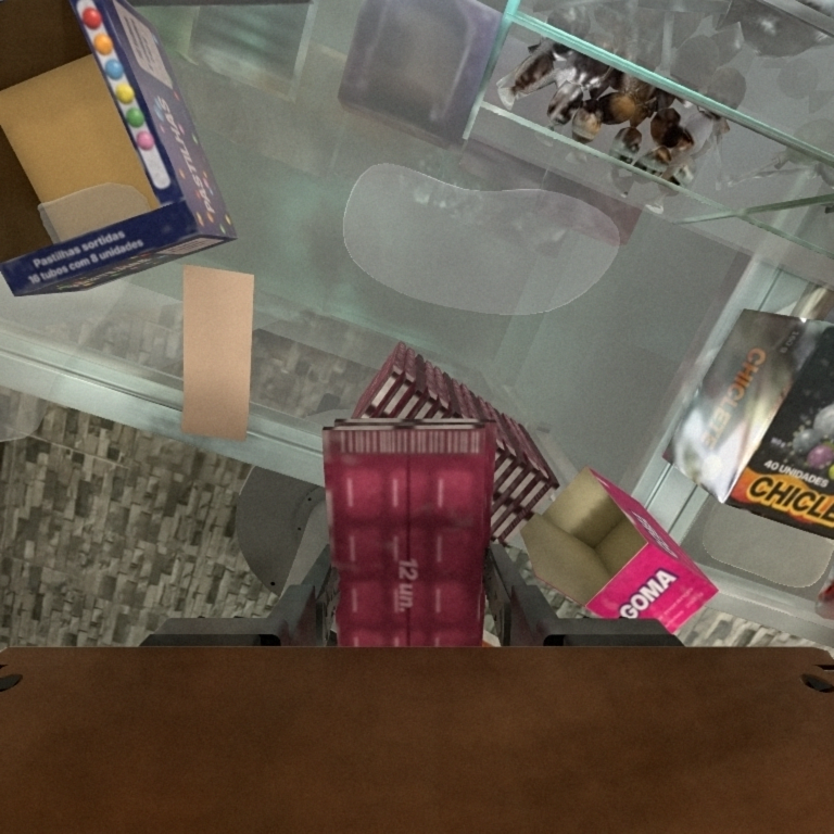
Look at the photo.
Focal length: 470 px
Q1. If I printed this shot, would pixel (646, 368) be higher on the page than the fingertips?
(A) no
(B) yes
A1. (B) yes

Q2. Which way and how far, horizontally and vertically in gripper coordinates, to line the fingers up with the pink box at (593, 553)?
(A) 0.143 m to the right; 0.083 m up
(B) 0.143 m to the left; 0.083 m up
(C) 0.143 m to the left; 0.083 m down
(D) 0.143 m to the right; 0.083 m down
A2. (D) 0.143 m to the right; 0.083 m down

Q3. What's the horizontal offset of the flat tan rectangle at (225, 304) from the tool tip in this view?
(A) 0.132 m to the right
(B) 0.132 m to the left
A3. (B) 0.132 m to the left

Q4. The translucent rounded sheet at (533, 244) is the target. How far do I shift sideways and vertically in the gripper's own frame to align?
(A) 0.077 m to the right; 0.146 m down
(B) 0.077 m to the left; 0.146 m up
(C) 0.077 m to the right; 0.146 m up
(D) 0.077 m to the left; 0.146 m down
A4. (C) 0.077 m to the right; 0.146 m up

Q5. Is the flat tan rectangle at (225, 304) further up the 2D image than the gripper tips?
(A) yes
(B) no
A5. (A) yes

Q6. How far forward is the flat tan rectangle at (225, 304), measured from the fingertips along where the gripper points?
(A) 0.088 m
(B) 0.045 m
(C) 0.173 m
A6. (C) 0.173 m

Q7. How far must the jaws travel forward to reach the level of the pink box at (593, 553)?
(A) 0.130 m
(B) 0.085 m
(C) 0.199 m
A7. (C) 0.199 m

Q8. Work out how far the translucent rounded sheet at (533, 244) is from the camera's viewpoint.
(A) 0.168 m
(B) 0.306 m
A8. (B) 0.306 m

